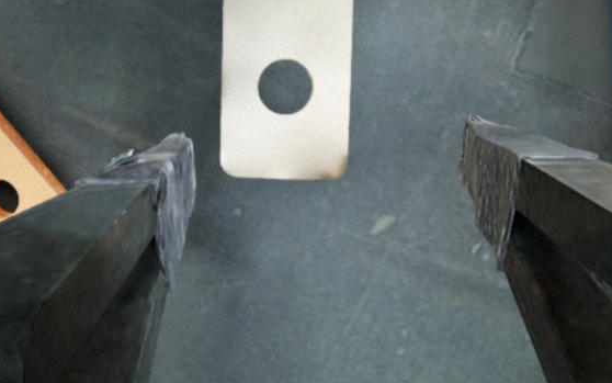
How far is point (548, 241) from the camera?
127mm

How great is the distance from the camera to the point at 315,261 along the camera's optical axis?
0.831 ft

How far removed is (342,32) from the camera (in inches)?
6.62

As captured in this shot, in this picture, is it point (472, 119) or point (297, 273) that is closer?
point (472, 119)

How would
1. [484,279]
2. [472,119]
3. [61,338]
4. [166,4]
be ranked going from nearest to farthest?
[61,338] → [472,119] → [166,4] → [484,279]

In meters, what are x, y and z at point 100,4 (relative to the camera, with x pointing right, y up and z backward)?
(-0.067, 0.061, -0.236)

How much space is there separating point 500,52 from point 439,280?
0.08 m

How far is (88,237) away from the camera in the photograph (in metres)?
0.09

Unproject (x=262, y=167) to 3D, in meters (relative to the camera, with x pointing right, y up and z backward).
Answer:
(-0.010, 0.006, -0.172)

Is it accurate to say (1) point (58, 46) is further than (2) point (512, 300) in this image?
No

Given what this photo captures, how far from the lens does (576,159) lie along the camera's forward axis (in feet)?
0.38

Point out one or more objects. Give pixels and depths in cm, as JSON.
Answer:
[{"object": "flat wooden strip", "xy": [315, 139], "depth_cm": 17.1}]

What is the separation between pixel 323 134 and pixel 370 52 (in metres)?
0.08

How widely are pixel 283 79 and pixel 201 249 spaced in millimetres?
65

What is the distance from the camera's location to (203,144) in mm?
245

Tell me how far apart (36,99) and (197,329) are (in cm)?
9.6

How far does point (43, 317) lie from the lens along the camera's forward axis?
0.07 m

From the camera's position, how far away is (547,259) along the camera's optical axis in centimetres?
12.4
